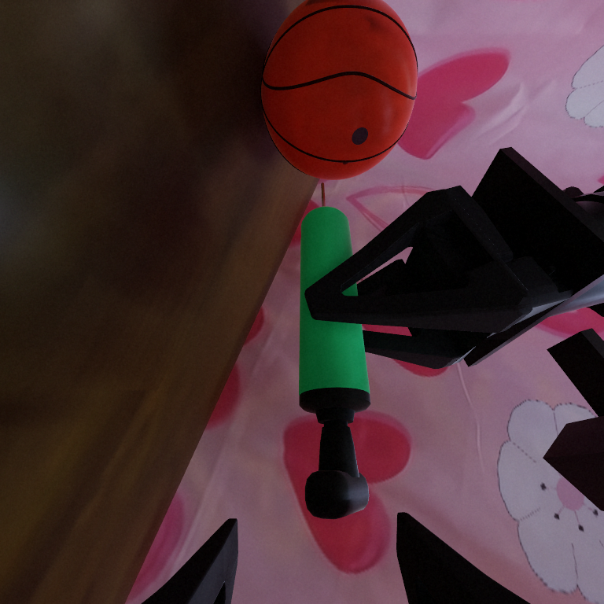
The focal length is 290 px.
Query: Along the approach direction, how far is the spot at pixel (x=119, y=430) past the fingertips?
Result: 0.105 m
Query: Along the approach direction, how far is the spot at pixel (x=51, y=233) past the fingertips?
Result: 0.038 m
Query: Along the approach direction, how far is the green hand pump seen at (x=337, y=398) past the fingertips?
Result: 0.018 m
Query: Along the approach direction, how far is the orange basketball seen at (x=332, y=133) past the fingertips?
Result: 0.131 m
Query: Along the approach direction, how far is the spot at pixel (x=75, y=44) past the fingertips?
Result: 0.032 m
